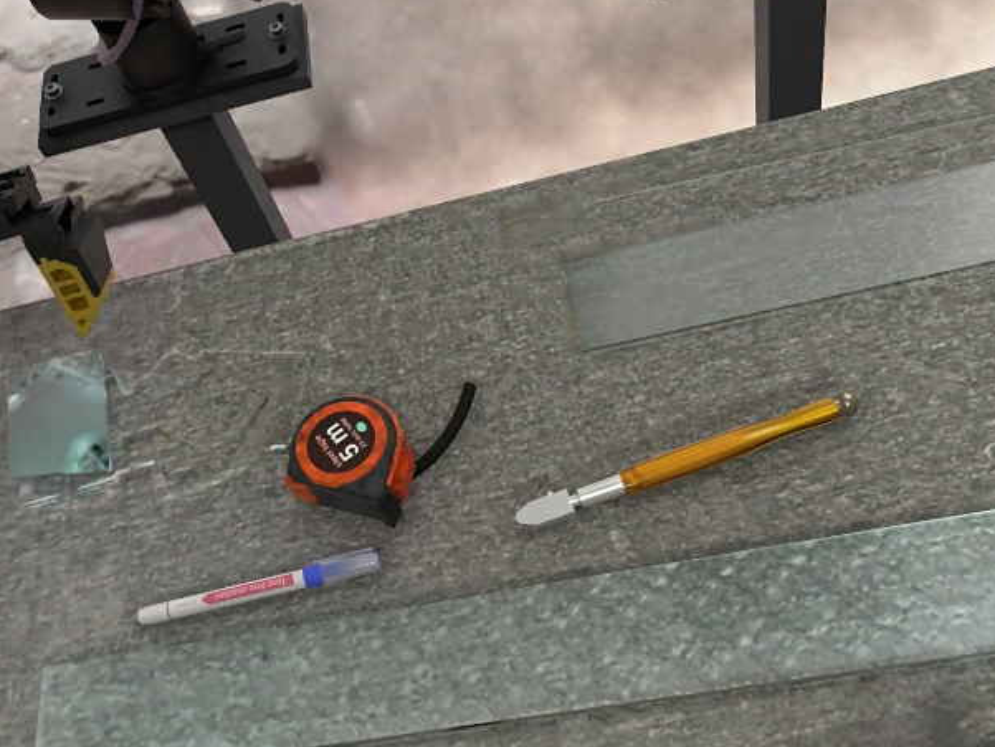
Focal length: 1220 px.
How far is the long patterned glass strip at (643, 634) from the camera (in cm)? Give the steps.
Physical size: about 6.8 cm
Edge pixels: (633, 568), (654, 702)
Size in pixels = sqrt((654 - 633)^2 + (702 - 568)^2) = 136 px
Distance from the camera = focal length * physical size / size in pixels = 1220 * 6.8 / 136 = 61.0 cm
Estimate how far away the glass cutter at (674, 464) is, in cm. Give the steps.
Physical size: about 18.5 cm
Edge pixels: (515, 520), (858, 401)
Size in pixels = sqrt((858 - 515)^2 + (520 - 401)^2) = 363 px
Distance from the camera = focal length * physical size / size in pixels = 1220 * 18.5 / 363 = 62.2 cm
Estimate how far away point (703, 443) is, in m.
0.63
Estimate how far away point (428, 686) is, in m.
0.61
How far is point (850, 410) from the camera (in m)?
0.62
